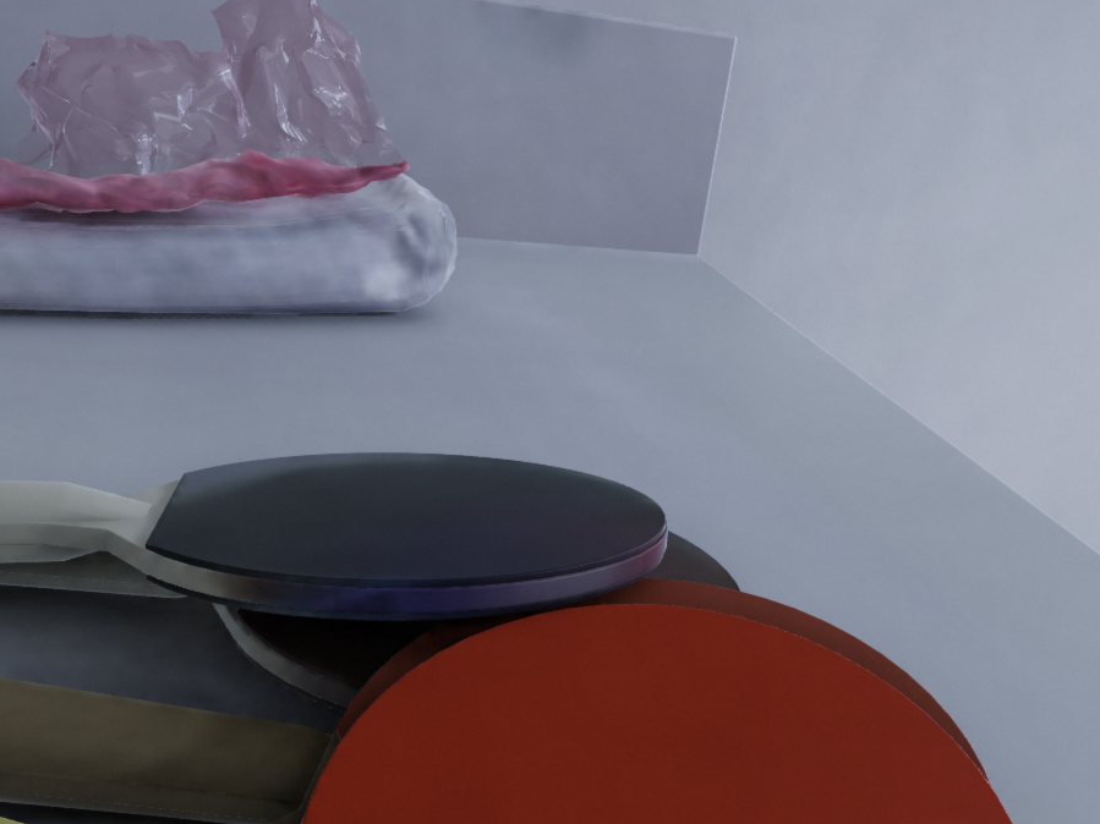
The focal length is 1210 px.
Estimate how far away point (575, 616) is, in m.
0.299
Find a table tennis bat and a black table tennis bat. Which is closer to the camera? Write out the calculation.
Table tennis bat: pixel (14, 737), depth ≈ 26.8 cm
Black table tennis bat: pixel (395, 504), depth ≈ 35.6 cm
Compare the depths: 26.8 < 35.6
Answer: table tennis bat
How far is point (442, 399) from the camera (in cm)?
55.4
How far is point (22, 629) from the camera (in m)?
0.342
